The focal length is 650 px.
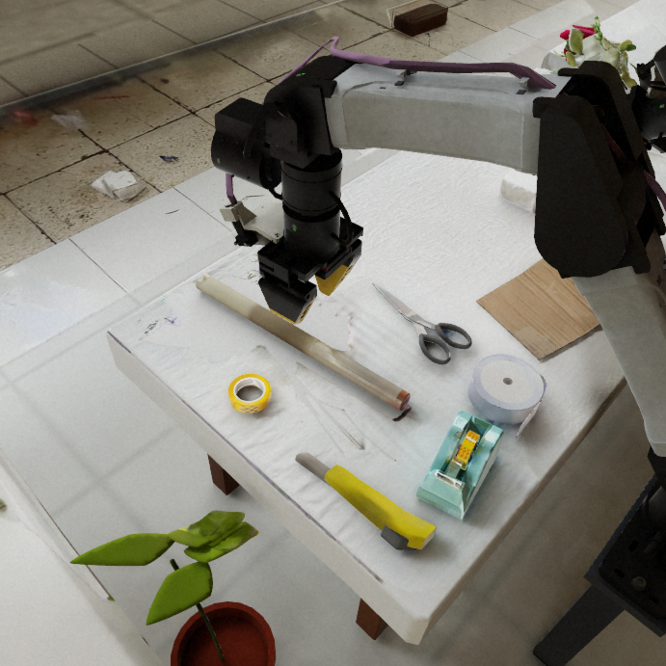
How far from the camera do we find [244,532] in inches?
26.56

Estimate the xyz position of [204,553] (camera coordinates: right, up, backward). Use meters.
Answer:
(-0.128, -0.220, -0.650)

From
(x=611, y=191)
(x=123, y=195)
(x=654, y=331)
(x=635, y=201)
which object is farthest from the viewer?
(x=123, y=195)

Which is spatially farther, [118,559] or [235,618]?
[235,618]

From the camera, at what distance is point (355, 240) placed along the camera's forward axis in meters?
0.685

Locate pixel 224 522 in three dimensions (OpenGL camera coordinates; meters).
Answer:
(-0.113, -0.197, -0.675)

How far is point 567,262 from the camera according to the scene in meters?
0.472

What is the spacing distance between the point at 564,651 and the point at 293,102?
2.663 ft

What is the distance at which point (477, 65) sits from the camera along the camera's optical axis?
1.513 ft

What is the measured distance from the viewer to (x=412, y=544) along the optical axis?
63.0cm

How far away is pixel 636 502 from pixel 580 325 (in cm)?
25.9

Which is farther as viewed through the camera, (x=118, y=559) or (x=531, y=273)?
(x=531, y=273)

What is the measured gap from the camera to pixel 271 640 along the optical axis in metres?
0.839

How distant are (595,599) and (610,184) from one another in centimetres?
56.7

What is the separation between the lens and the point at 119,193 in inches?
64.84

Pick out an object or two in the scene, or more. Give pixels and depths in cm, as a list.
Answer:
- white roll (506, 400): 73.4 cm
- teal tape dispenser (467, 466): 69.5 cm
- beige roll (368, 381): 75.3 cm
- orange tape roll (245, 405): 73.1 cm
- potted plant (203, 646): 85.4 cm
- yellow utility knife (368, 501): 65.1 cm

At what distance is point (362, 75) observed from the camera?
20.29 inches

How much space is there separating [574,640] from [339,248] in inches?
24.41
